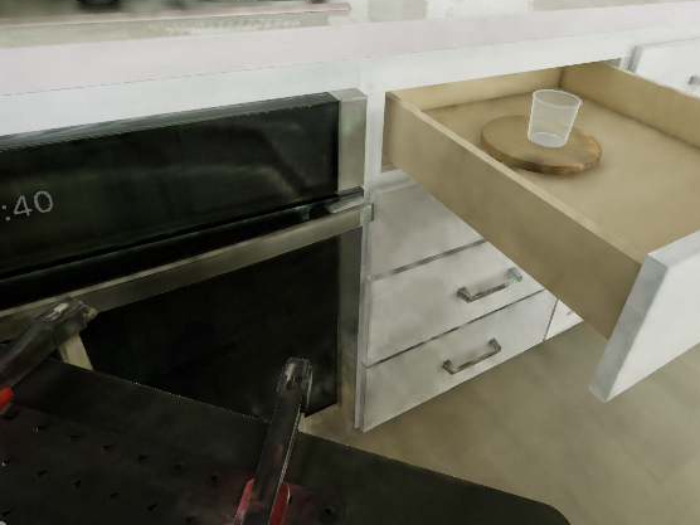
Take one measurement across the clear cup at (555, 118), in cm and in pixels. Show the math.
Real size ~ 6.0 cm
Endpoints: (530, 115), (574, 121)
Apparent size = sqrt((574 - 530)**2 + (121 - 115)**2) = 44 px
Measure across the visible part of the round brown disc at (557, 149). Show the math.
Real size ~ 17.3 cm
Endpoints: (480, 133), (600, 159)
Apparent size = sqrt((600 - 480)**2 + (159 - 133)**2) = 123 px
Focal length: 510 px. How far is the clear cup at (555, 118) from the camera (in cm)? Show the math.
Distance from the camera = focal length * real size / apparent size = 510 * 6.0 / 44 = 69.5 cm
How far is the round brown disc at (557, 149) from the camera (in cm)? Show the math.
Distance from the camera = focal length * real size / apparent size = 510 * 17.3 / 123 = 71.7 cm
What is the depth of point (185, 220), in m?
0.58
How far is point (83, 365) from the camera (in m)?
0.42
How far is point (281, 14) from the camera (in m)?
0.57
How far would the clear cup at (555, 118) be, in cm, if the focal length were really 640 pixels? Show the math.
Distance from the camera = focal length * real size / apparent size = 640 * 6.0 / 44 = 87.3 cm
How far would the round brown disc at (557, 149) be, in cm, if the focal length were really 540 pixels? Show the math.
Distance from the camera = focal length * real size / apparent size = 540 * 17.3 / 123 = 76.0 cm
